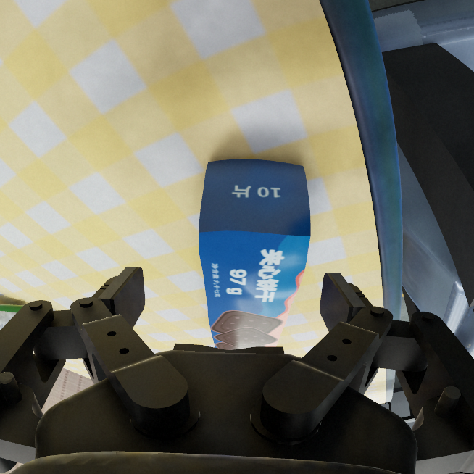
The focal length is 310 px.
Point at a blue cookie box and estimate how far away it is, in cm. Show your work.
Position in the image: (266, 224)
Opposite edges: (199, 254), (308, 254)
Span in the image = 308 − 199 = 109 px
True span ≈ 4.8 cm
Depth = focal length × true span / span in the image = 310 × 4.8 / 109 = 13.7 cm
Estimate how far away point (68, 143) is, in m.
0.148
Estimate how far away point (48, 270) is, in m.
0.256
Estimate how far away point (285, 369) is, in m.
0.061
